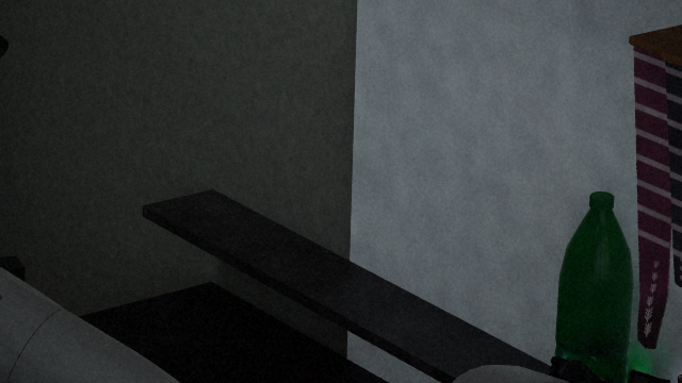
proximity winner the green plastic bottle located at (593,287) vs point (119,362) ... point (119,362)
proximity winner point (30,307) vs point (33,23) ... point (30,307)
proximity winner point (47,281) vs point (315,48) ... point (315,48)
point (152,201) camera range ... 4.4m
